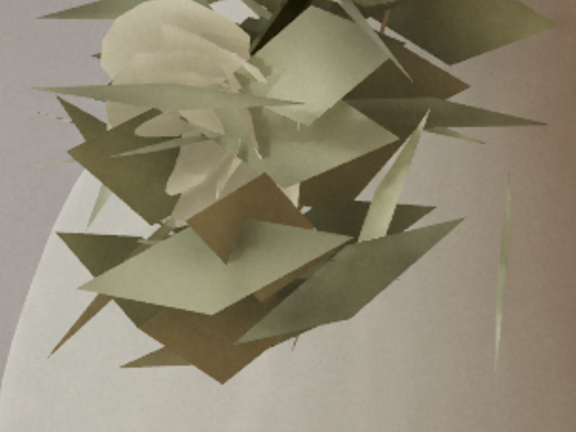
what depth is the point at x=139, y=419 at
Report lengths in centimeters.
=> 46.0 cm
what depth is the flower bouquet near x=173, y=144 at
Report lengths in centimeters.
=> 31.8 cm
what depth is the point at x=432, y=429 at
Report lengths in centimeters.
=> 44.6 cm
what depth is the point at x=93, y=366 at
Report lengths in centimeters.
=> 46.7 cm
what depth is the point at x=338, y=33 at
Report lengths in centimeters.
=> 30.9 cm
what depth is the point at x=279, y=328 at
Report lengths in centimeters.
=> 30.5 cm
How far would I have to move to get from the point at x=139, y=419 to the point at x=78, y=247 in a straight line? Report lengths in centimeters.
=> 12.1 cm
